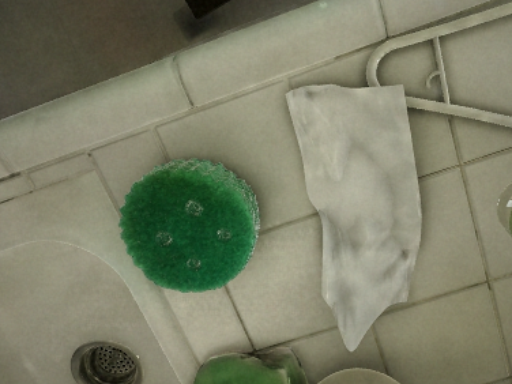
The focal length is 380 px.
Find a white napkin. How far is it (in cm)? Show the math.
Location: (365, 247)
Edge pixels: (343, 87), (384, 309)
Apparent size = √((384 - 343)² + (309 - 87)²) = 226 px
Physical size ≈ 18.8 cm
Depth = focal length · physical size / apparent size = 380 · 18.8 / 226 = 31.6 cm
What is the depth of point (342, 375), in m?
0.33
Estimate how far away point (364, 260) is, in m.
0.32
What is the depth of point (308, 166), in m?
0.31
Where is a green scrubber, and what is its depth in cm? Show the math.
Location: (211, 237)
Edge pixels: (118, 225), (260, 225)
Apparent size = 260 - 118 = 142 px
Physical size ≈ 10.2 cm
Depth = focal length · physical size / apparent size = 380 · 10.2 / 142 = 27.3 cm
